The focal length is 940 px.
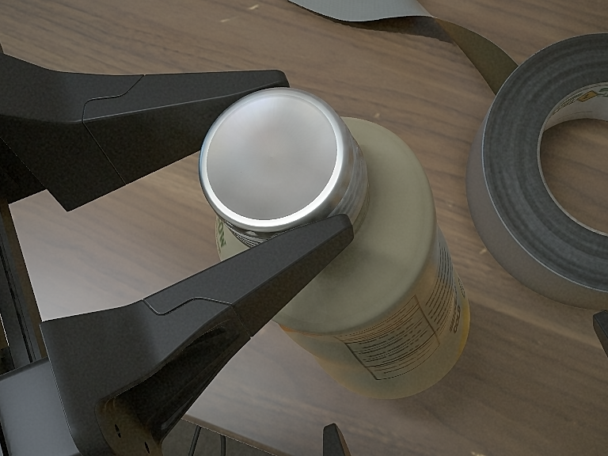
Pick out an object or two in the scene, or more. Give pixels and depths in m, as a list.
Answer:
- grey duct tape (506, 221): 0.449 m
- silver bottle cap (278, 148): 0.225 m

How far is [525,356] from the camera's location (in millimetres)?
482

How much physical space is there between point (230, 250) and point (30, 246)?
0.264m

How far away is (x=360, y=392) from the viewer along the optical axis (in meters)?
0.365

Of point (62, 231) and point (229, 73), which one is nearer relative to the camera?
point (229, 73)

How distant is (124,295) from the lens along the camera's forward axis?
0.491 m

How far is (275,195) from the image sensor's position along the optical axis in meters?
0.221

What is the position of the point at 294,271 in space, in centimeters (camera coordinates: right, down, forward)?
(-0.2, 1.0, 21.7)

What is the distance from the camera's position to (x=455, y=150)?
50.9 cm

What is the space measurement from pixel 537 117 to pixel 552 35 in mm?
86

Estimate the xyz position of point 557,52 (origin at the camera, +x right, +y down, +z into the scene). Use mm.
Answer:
(127, -87, 470)

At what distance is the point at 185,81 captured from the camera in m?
0.232

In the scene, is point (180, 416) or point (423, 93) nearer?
point (180, 416)

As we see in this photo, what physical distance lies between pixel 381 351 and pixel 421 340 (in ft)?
0.057

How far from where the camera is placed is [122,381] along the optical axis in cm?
19.5

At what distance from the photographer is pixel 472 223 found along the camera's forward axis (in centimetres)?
49.9

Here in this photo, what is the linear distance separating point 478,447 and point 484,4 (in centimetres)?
24.3

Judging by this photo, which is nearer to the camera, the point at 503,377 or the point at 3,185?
the point at 3,185
